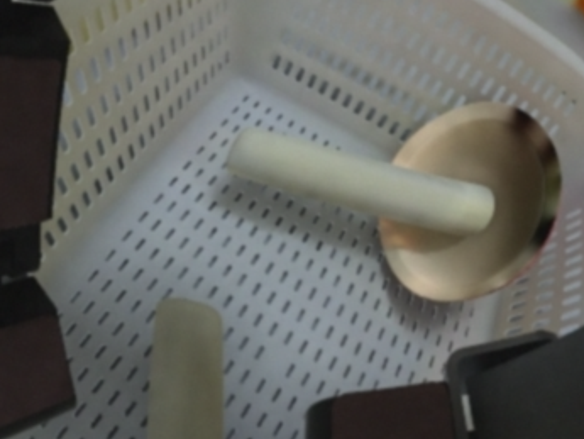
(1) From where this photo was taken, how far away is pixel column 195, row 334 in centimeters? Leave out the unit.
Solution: 11.7
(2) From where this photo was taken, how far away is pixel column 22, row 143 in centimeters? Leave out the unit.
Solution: 5.9
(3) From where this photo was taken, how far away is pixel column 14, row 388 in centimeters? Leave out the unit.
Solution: 6.5
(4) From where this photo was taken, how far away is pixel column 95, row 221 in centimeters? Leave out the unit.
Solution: 17.5
